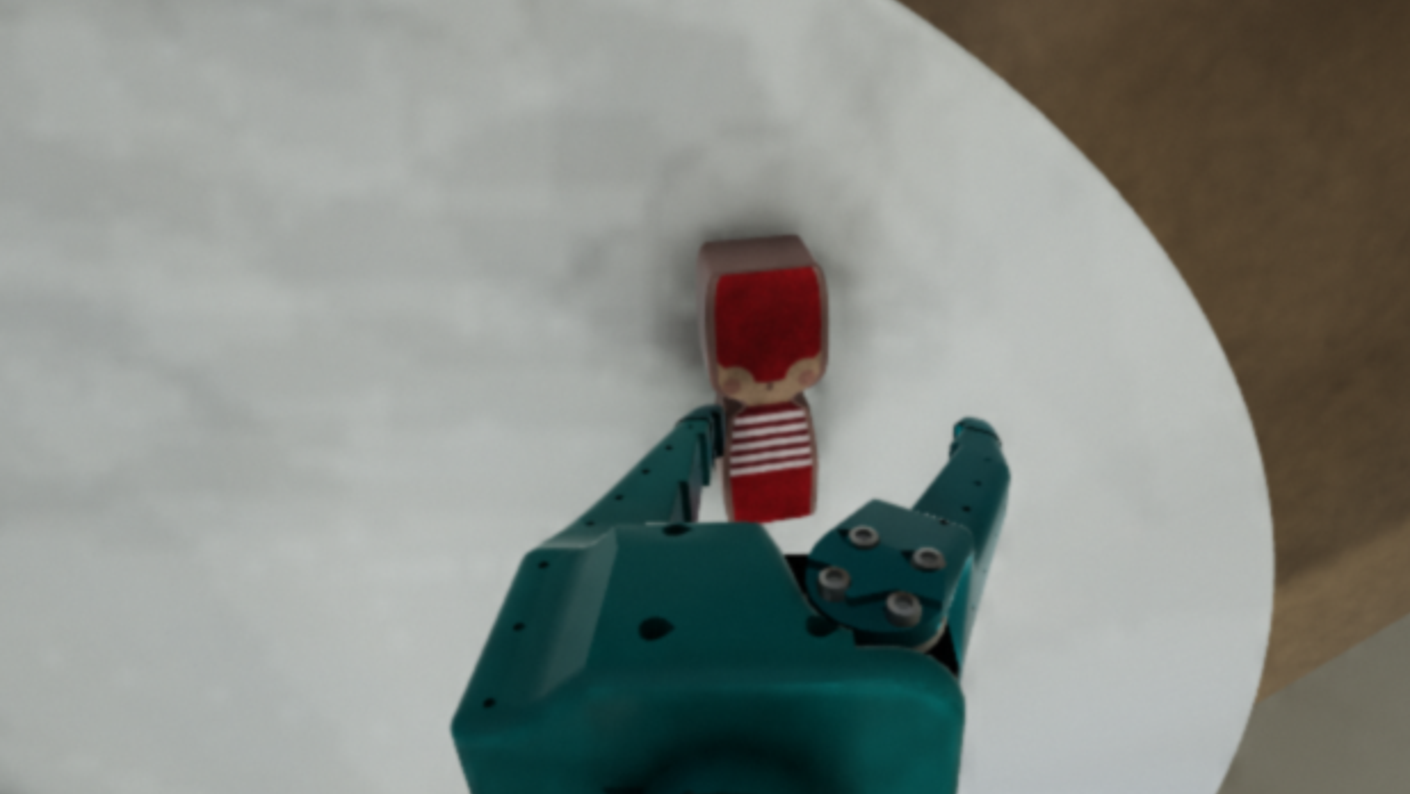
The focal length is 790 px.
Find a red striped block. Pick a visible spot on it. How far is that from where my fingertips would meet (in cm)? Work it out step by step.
Where the fingertips would meet: pixel (779, 415), depth ≈ 19.1 cm
Red striped block: pixel (770, 475), depth ≈ 20.0 cm
Ahead = object depth − fingertip depth = 20.0 − 19.1 = 0.9 cm
Right of the fingertips ≈ -0.2 cm
Down from the fingertips ≈ 1.6 cm
Straight-line distance = √(ahead² + right² + down²) = √(0.9² + (-0.2)² + 1.6²) = 1.8 cm
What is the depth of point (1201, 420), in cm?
25.1
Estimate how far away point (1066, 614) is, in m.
0.283
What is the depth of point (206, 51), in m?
0.148
